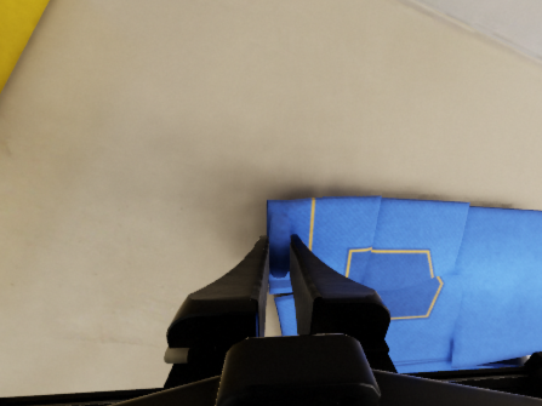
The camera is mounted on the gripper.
Compute the depth of the point at <56, 343> in camera coordinates. Say it as you would aloud. One hundred seventy millimetres
Compute the depth of the point at <127, 355> in camera coordinates. Say it as you would aloud. One hundred sixty-eight millimetres
Compute the depth of the point at <429, 34> in camera coordinates. Say it as you would aloud. One hundred sixty-seven millimetres
Compute the depth of the point at <175, 307> in camera coordinates. Say it as you would aloud. One hundred sixty-eight millimetres
Compute the depth of the point at <35, 44> in camera coordinates. Say it as you would aloud. One hundred seventy-six millimetres
Compute the depth of the point at <159, 279> in camera coordinates. Say it as you would aloud. One hundred sixty-nine millimetres
